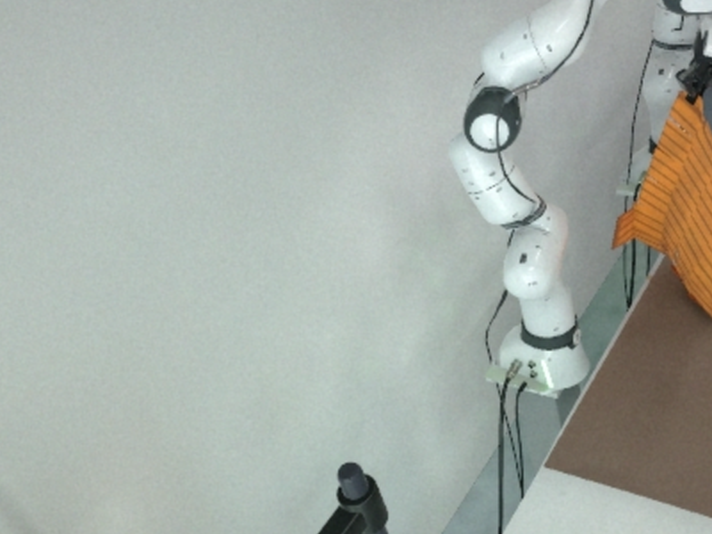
Input: how far is it the point at 485,47 to the point at 679,50
Give it in m. Just the number.
Output: 0.93
Input: What distance separates the point at 559,294 from the point at 709,155 (m)? Just the number.
Output: 0.39
Input: Hey, which is nearer the camera, the point at 485,47 or the point at 663,102?
Output: point at 485,47
